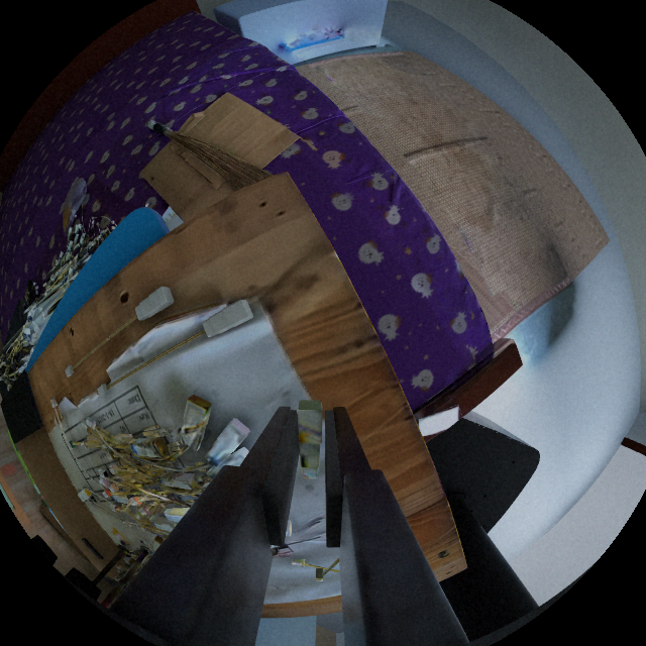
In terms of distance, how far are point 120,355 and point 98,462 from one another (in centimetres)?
12.7

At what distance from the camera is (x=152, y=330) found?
13.3 cm

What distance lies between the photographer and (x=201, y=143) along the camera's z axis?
41.3 cm

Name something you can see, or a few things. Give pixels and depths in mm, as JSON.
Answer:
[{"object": "small tapered block", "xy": [154, 305], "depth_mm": 128}, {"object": "twig broom", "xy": [245, 173], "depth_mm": 419}, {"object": "brown cardboard sheets", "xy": [231, 119], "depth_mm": 426}]

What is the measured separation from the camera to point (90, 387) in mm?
140

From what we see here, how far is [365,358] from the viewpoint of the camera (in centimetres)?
13.8

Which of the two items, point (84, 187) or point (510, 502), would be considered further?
point (510, 502)

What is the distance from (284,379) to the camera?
138mm

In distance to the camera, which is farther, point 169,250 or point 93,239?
point 93,239

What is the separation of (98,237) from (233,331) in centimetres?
61.6

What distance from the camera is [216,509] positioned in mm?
26

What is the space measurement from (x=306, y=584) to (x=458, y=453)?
499 mm

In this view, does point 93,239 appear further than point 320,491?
Yes

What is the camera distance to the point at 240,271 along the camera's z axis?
0.14 m

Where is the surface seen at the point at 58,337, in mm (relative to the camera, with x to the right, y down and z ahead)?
(-248, 14, 139)

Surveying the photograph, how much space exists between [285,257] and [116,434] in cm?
19.4

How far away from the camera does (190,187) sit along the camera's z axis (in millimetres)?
430

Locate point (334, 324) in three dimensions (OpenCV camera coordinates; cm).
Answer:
(0.6, 0.1, 13.7)
